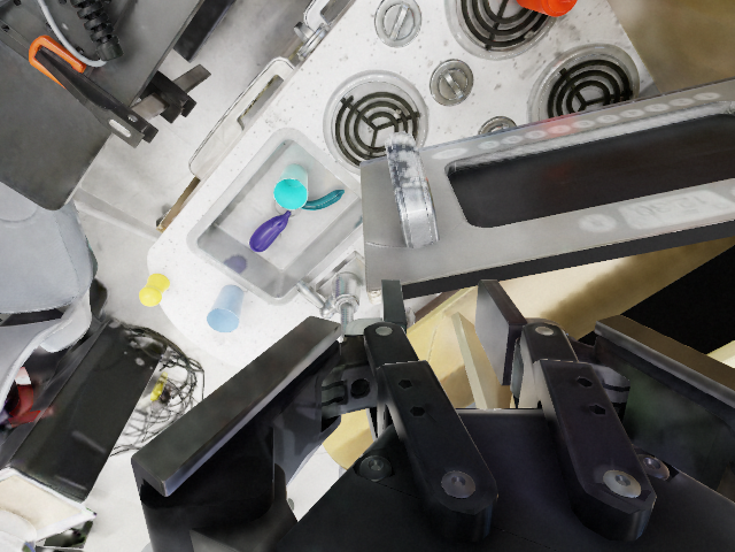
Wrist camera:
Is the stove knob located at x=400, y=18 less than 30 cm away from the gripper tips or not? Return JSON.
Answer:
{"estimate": false}
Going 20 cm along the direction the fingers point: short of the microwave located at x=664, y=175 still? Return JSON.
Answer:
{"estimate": false}
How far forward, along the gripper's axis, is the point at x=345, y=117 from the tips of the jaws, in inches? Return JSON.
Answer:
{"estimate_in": 17.4}
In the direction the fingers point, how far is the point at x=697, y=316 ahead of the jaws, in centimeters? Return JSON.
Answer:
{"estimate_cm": 19.3}
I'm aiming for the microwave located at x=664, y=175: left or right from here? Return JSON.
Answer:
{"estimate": "right"}
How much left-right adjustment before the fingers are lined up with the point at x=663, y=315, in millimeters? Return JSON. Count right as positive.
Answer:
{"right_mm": 248}
